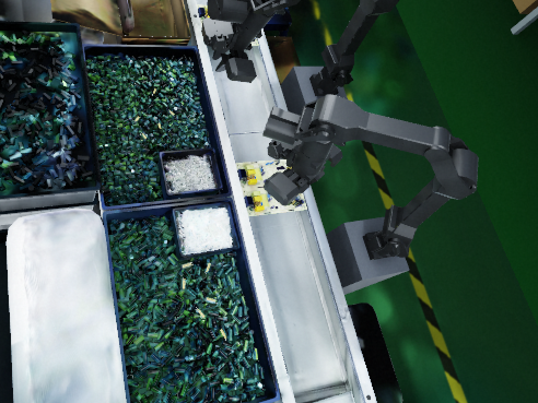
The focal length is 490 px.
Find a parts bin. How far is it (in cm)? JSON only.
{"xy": [33, 131], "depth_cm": 89.5}
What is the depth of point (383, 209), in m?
2.107
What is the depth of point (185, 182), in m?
1.043
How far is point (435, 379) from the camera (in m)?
1.837
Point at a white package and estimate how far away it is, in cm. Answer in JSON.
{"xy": [50, 273], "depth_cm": 82.9}
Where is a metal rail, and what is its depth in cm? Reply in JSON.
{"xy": [361, 387], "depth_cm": 96.0}
